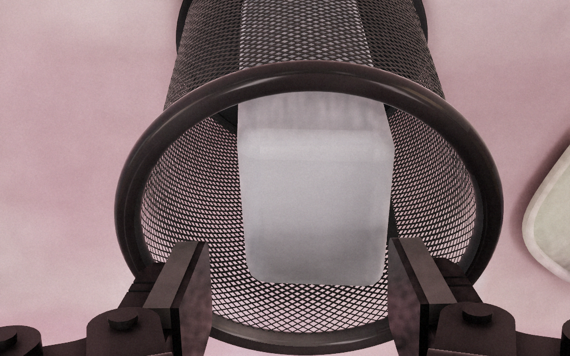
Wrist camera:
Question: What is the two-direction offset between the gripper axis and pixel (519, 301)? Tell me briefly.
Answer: Move 10.4cm right and 7.5cm down.

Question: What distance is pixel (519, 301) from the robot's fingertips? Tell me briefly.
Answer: From the fingertips, the distance to pixel (519, 301) comes to 19.7cm.

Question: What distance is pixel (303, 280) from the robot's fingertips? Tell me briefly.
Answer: From the fingertips, the distance to pixel (303, 280) comes to 2.1cm.

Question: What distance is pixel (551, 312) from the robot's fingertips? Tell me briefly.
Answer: From the fingertips, the distance to pixel (551, 312) comes to 21.1cm.

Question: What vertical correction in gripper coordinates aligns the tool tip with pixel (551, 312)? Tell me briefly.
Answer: It's 8.2cm down.

